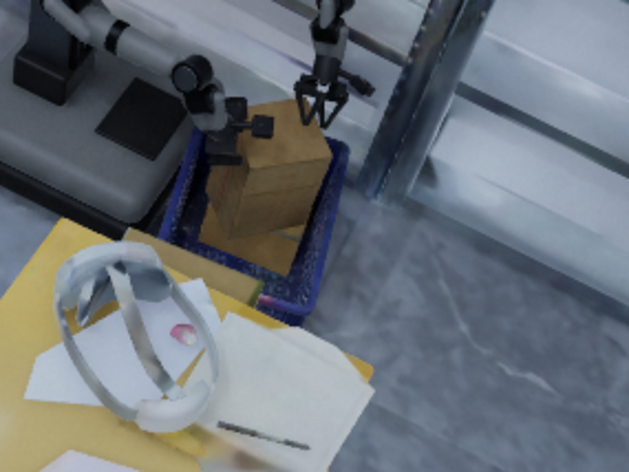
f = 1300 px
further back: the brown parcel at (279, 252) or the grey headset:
brown parcel
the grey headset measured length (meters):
0.31
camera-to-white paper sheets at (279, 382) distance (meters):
1.97
